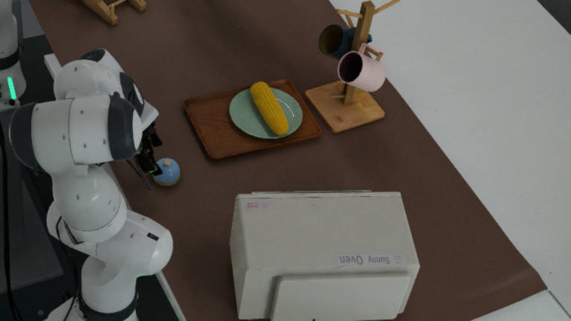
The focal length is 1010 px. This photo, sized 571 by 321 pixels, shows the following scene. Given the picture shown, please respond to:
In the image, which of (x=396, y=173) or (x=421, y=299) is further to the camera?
(x=396, y=173)

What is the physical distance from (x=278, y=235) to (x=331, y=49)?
27.37 inches

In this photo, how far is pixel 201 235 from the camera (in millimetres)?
2288

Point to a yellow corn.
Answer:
[271, 103]

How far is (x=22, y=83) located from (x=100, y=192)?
3.529 ft

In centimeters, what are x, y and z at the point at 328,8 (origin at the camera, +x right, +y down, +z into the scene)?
(12.2, -43.5, 289.7)

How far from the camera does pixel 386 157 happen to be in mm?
2532

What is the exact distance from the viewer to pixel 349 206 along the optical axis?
213.1 centimetres

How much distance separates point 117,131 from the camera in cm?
165.8

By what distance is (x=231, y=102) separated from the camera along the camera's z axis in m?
2.56

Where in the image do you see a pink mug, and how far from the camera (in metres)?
(370, 71), 2.456 metres

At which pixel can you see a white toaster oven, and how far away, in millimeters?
(374, 253), 2054 millimeters

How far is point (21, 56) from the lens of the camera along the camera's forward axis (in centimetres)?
370.4

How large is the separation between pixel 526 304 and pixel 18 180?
57.59 inches

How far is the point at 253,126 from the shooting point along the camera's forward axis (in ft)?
8.30

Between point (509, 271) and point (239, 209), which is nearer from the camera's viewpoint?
point (239, 209)

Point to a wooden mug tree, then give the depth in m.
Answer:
(336,96), 2.598 m

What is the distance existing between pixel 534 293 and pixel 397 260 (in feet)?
1.41

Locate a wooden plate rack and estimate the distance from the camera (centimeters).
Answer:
(103, 9), 273.4 centimeters

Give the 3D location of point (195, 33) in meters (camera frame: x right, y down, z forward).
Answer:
(-0.247, -0.348, 2.764)

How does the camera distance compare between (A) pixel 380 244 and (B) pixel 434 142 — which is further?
(B) pixel 434 142

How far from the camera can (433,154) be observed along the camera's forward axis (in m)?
2.55
